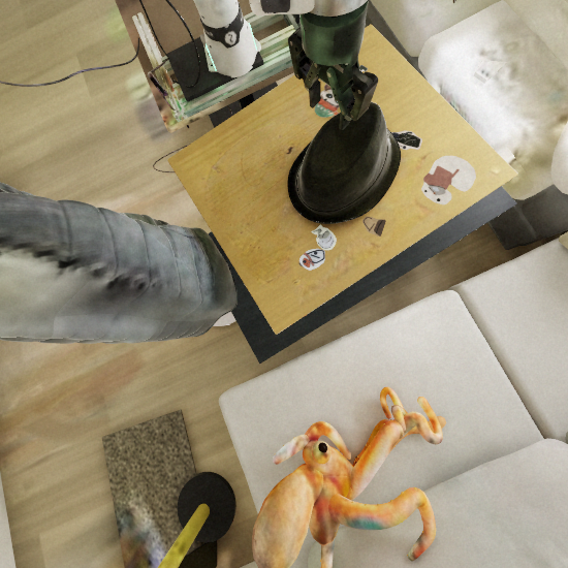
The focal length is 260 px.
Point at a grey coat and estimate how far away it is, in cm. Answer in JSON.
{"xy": [34, 257], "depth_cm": 31.9}
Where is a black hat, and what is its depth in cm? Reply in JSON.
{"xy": [350, 171], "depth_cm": 46.6}
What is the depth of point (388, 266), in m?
1.06
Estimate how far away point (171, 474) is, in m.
1.39
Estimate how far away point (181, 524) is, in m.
1.32
